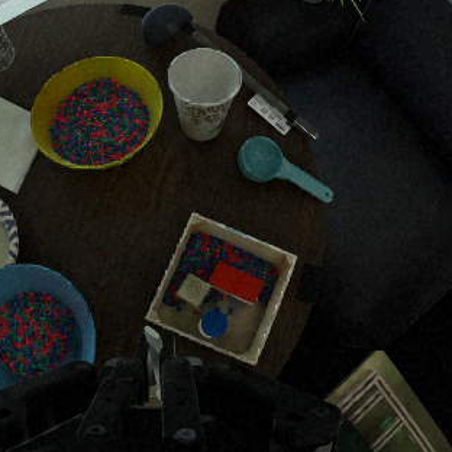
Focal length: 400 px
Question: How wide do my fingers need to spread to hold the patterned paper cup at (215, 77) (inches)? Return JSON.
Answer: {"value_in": 3.3}

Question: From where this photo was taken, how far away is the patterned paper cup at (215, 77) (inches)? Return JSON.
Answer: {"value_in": 19.4}

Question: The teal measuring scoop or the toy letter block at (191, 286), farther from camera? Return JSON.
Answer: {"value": "teal measuring scoop"}

